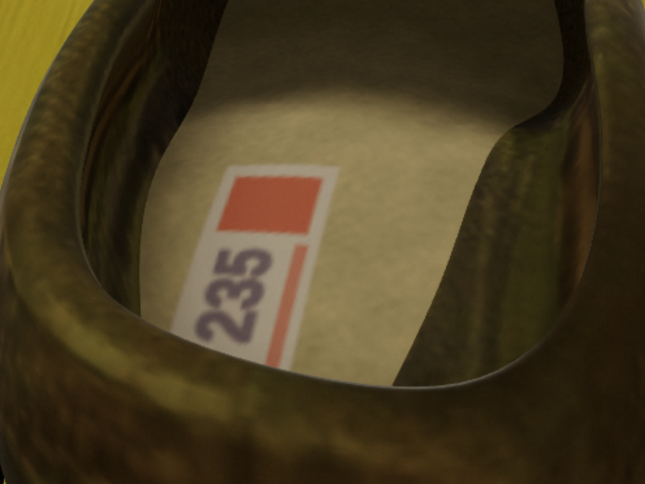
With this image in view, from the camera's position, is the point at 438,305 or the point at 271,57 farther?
the point at 271,57

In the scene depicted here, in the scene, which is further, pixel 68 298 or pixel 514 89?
pixel 514 89

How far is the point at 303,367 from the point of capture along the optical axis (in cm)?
14.8

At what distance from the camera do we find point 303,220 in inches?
6.54

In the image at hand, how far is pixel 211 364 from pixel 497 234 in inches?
3.42

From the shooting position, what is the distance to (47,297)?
0.094 metres

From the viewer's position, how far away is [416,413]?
0.089 m

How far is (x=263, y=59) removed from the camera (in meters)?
0.223

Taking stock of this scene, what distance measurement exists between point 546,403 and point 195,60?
140mm

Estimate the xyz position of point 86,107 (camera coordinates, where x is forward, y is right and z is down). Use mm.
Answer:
(126, -27, -15)

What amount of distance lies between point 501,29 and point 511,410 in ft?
0.493

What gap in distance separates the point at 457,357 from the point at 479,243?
0.85 inches

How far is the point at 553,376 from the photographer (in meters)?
0.098

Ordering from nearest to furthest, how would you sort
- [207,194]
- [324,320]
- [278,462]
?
[278,462], [324,320], [207,194]

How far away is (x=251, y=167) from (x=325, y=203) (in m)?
0.016

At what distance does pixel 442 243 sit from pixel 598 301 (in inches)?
2.33

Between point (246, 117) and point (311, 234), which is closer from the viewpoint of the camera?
point (311, 234)

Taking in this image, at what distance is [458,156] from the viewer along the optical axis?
180 mm

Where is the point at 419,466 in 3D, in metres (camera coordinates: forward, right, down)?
(0.088, 0.008, 0.018)

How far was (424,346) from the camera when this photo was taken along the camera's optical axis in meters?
0.151

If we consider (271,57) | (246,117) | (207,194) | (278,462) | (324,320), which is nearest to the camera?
(278,462)

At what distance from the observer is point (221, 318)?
155mm

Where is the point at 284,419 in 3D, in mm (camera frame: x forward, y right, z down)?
(85, -3, 14)
